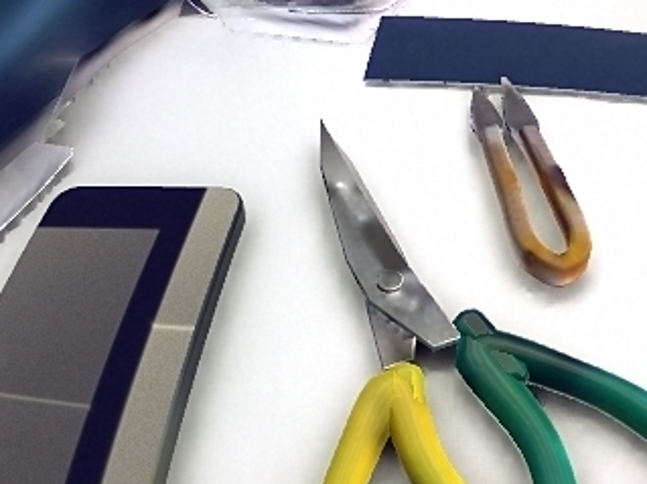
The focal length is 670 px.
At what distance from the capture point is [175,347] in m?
0.18

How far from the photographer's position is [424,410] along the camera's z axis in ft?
0.52

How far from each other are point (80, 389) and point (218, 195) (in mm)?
78

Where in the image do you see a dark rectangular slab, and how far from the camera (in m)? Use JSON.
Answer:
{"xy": [98, 292], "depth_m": 0.197}

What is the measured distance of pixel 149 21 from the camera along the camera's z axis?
0.33 m

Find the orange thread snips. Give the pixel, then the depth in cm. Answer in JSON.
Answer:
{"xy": [516, 227], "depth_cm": 19.3}

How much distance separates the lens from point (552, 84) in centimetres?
25.8

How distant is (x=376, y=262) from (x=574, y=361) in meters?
0.06

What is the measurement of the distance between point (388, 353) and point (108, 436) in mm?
76

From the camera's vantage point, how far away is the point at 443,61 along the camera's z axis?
0.28 meters

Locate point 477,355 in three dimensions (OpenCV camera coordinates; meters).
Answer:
(0.039, 0.029, 0.165)

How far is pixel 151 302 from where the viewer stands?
19.1 centimetres

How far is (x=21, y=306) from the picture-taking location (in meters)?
0.20

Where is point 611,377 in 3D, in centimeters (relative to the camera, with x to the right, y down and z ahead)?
(7.1, 3.4, 15.5)

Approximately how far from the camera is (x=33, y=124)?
0.25 metres
